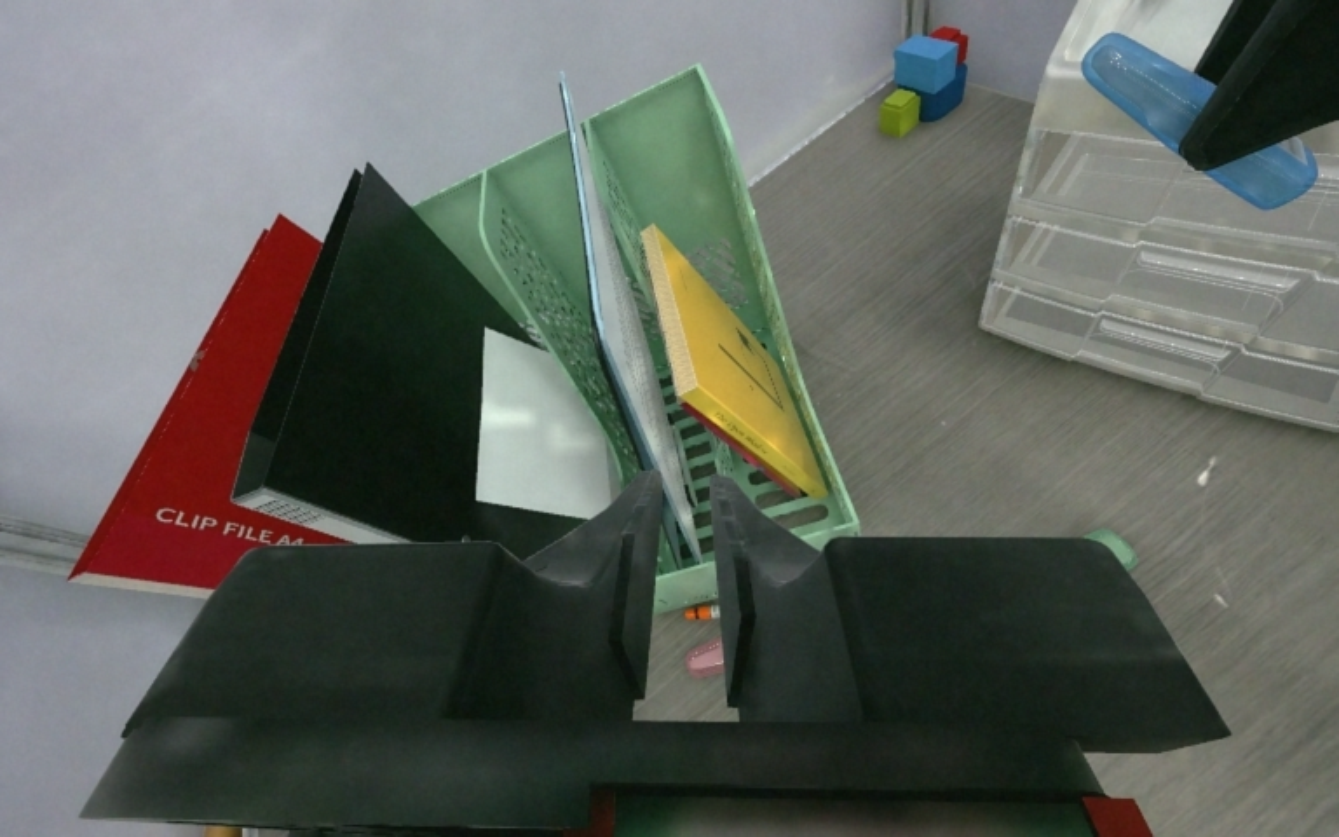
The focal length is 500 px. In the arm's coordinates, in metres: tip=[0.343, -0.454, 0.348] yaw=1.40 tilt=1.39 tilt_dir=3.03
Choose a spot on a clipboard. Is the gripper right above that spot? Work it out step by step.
Clipboard: pixel (644, 431)
Spot straight below the gripper: (805, 621)
Error right in the picture: about -0.036 m
Error up in the picture: about 0.046 m
Picture right, in the arm's axes = (cos(yaw), sin(yaw)) = (cos(1.40), sin(1.40)) = (0.170, 0.985)
Picture up, in the arm's axes = (-sin(yaw), cos(yaw)) = (-0.985, 0.170)
Move = error right * picture right + error up * picture up = -0.036 * (0.170, 0.985) + 0.046 * (-0.985, 0.170) = (-0.051, -0.028) m
Goal = tip + move = (0.343, -0.454) + (-0.051, -0.028) = (0.292, -0.482) m
Distance to move = sqrt((-0.051)^2 + (-0.028)^2) = 0.058 m
Lined up (within 0.02 m)? 0.058 >= 0.02, so no
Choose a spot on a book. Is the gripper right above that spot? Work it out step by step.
Book: pixel (706, 340)
Spot straight below the gripper: (805, 621)
Error right in the picture: about -0.023 m
Error up in the picture: about 0.145 m
Picture right, in the arm's axes = (cos(yaw), sin(yaw)) = (cos(1.40), sin(1.40)) = (0.170, 0.985)
Picture up, in the arm's axes = (-sin(yaw), cos(yaw)) = (-0.985, 0.170)
Move = error right * picture right + error up * picture up = -0.023 * (0.170, 0.985) + 0.145 * (-0.985, 0.170) = (-0.147, 0.002) m
Goal = tip + move = (0.343, -0.454) + (-0.147, 0.002) = (0.196, -0.452) m
Distance to move = sqrt((-0.147)^2 + 0.002^2) = 0.147 m
Lined up (within 0.02 m)? 0.147 >= 0.02, so no
